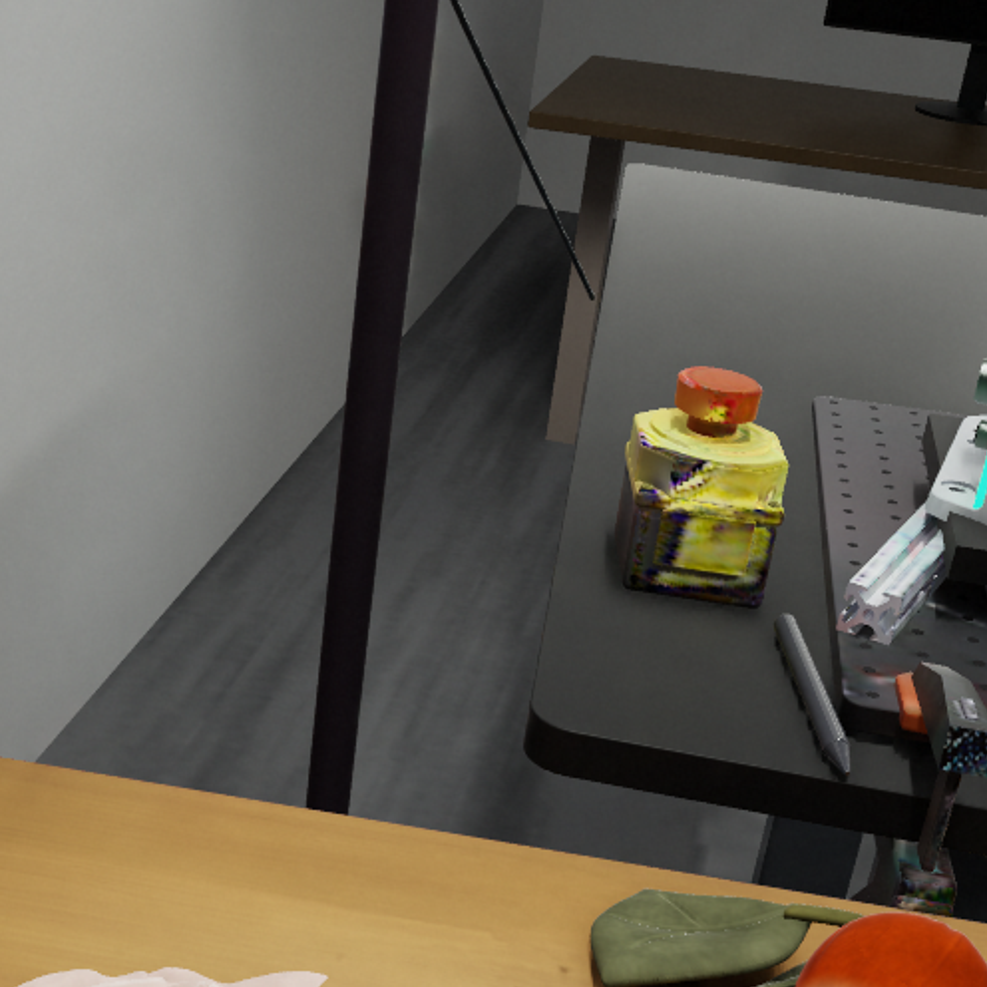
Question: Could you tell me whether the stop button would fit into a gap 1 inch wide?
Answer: no

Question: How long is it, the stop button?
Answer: 4.4 inches

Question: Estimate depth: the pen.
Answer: 30.7 inches

